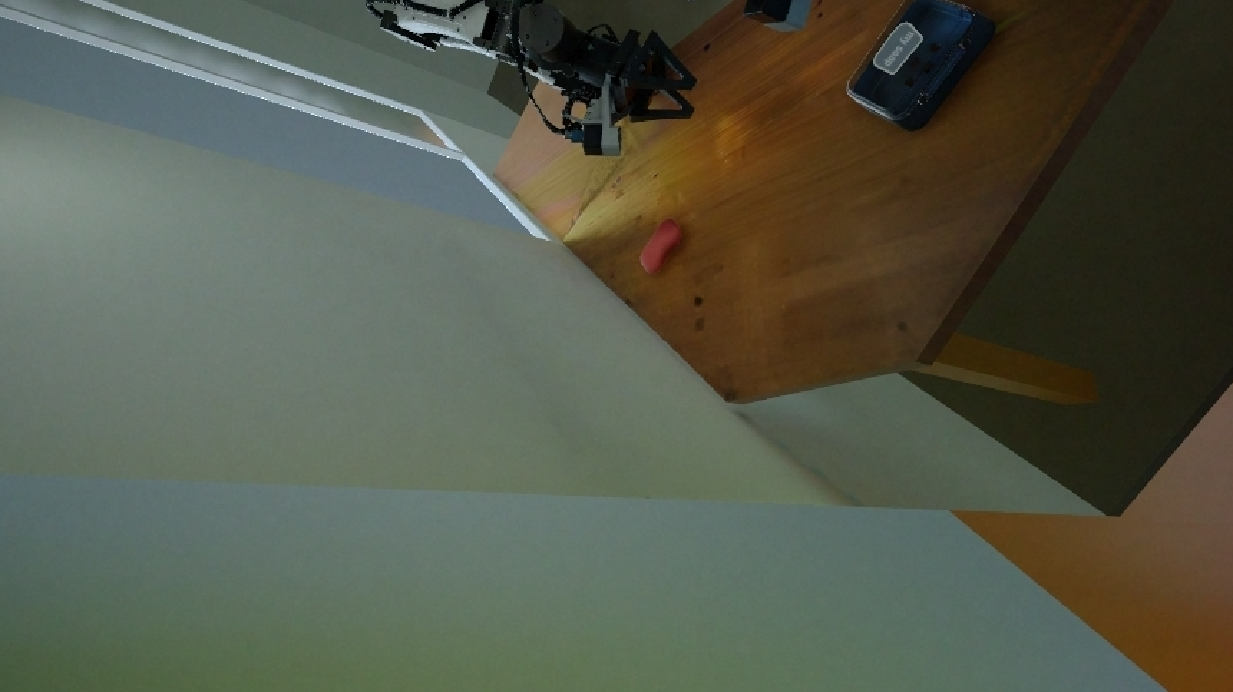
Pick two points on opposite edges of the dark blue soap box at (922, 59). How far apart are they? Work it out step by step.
Actual span ≈ 9.4 cm
Edge pixels: (882, 31), (957, 84)
Apparent span = √((957 - 882)² + (84 - 31)²) = 92 px
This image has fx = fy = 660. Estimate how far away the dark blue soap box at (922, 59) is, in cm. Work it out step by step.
Depth = focal length × actual span / apparent span = 660 × 9.4 / 92 = 67.4 cm
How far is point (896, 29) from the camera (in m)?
0.693
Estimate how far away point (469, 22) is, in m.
0.886
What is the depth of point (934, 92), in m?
0.667
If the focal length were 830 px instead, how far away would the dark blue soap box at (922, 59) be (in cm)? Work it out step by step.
Depth = focal length × actual span / apparent span = 830 × 9.4 / 92 = 84.8 cm
